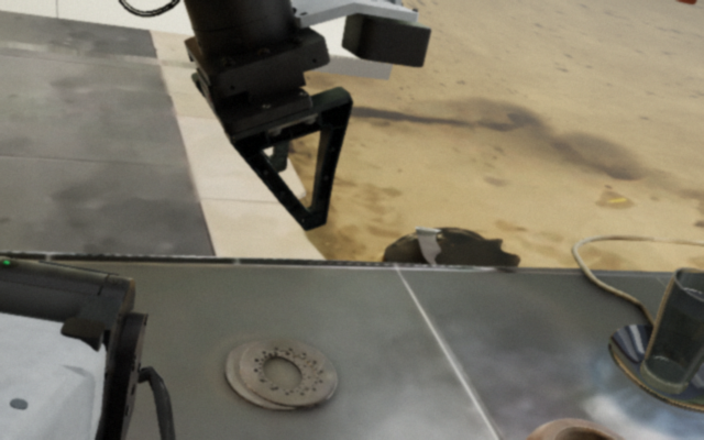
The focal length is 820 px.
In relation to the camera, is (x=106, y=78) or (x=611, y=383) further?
(x=106, y=78)

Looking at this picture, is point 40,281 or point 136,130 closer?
point 40,281

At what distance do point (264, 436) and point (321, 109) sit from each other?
389 millimetres

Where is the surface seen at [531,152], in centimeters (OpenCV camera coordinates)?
(41.6, -15.6, 189.1)

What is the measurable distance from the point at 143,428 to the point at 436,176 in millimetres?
1050

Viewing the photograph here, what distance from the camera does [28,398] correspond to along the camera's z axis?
201mm

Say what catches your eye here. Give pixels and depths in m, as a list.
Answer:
- flat ring disc [252, 363]: 0.786 m

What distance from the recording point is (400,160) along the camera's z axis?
1.675 metres

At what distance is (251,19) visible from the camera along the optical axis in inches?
17.04

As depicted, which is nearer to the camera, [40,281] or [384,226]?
[40,281]

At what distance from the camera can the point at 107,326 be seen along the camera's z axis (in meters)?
0.244

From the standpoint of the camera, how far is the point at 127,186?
122.2 centimetres

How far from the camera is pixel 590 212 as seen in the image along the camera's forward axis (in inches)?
65.89

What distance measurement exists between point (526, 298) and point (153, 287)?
1.500 ft

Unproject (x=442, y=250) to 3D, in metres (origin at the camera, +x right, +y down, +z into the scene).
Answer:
(0.149, 0.050, 1.344)

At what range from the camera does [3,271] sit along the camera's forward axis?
264 millimetres

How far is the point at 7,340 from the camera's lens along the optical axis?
0.728 feet

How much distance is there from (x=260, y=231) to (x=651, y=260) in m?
0.788
